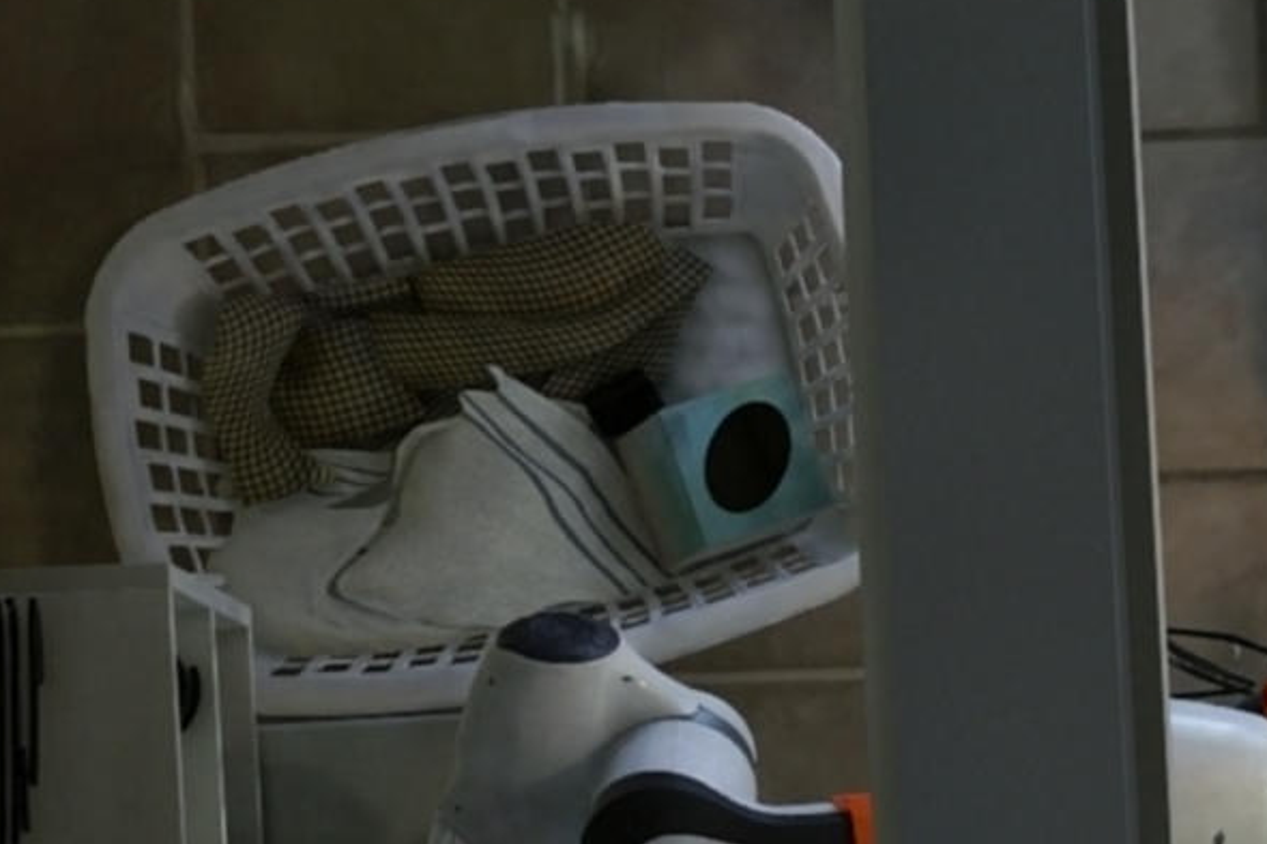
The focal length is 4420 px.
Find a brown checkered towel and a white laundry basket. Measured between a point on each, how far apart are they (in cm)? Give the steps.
Brown checkered towel: at (280, 372), depth ≈ 356.3 cm
White laundry basket: at (726, 310), depth ≈ 360.9 cm
Gap in the image plane ≈ 36.1 cm
Depth gap = 360.9 − 356.3 = 4.6 cm
Straight-line distance = √(gap in the image plane² + depth gap²) = √(36.1² + 4.6²) = 36.4 cm
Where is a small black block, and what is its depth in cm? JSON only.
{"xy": [613, 398], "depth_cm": 353.3}
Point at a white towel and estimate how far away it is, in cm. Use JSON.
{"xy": [462, 527], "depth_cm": 346.2}
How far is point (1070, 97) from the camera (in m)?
2.00
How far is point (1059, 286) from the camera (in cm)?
199.6
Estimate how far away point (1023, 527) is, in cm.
198.5
